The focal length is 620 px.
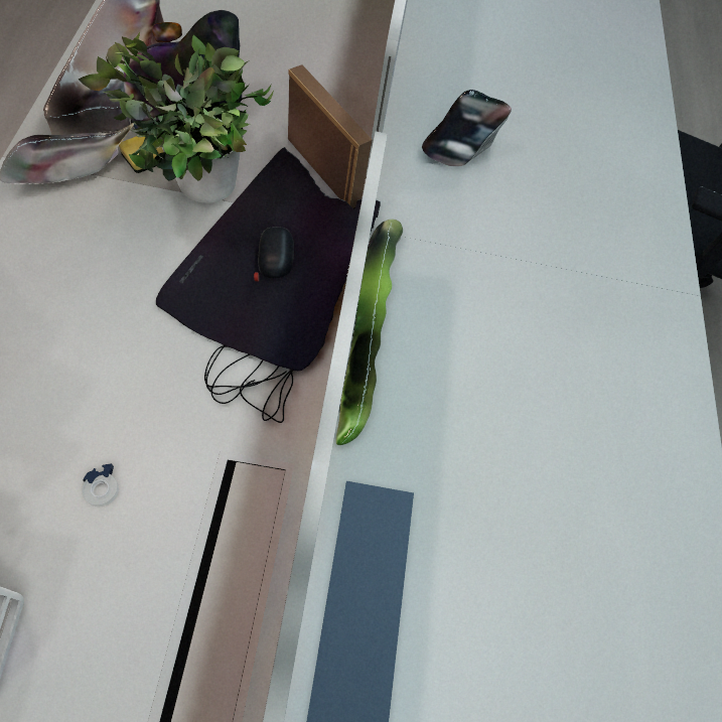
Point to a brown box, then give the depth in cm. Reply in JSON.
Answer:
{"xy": [347, 160], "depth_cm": 115.9}

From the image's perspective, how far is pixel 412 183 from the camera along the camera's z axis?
1.306m

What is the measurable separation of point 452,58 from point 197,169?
816 millimetres

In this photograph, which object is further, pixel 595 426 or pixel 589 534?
pixel 595 426

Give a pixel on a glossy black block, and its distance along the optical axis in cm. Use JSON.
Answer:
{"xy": [469, 109], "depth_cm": 127.0}

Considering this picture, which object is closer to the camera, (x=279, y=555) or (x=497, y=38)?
(x=279, y=555)

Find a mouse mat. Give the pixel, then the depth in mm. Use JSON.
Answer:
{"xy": [200, 299], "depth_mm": 1108}

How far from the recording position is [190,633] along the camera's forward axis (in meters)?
0.865

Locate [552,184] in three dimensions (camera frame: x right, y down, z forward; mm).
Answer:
(419, -386, 1354)

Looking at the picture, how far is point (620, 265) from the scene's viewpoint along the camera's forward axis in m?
1.270

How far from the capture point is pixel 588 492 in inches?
40.54

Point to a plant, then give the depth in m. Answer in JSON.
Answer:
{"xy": [200, 170], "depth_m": 1.026}

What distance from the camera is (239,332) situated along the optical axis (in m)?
1.079

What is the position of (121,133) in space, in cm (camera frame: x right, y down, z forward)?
(-45.7, -43.4, 119.2)

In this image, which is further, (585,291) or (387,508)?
(585,291)

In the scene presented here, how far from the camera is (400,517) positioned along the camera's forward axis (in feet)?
3.184

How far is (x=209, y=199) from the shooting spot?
1.205 m

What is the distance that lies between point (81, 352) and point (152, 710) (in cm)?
55.5

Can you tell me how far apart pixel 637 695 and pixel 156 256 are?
41.76 inches

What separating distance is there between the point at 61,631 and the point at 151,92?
82.6 centimetres

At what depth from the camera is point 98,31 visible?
3.935ft
